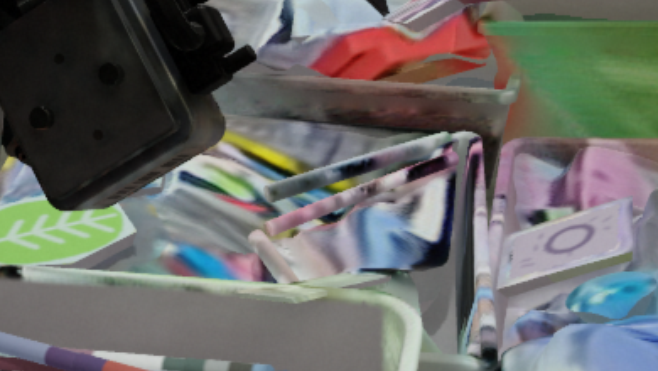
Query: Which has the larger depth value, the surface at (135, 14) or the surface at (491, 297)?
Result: The surface at (491, 297) is the more distant one.
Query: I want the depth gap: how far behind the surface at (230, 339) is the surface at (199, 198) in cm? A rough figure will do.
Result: About 12 cm further away.
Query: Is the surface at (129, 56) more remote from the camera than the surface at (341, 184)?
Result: No.
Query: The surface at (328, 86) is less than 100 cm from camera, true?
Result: Yes.
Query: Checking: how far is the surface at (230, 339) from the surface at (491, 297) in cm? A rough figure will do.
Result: Around 13 cm, point to point.
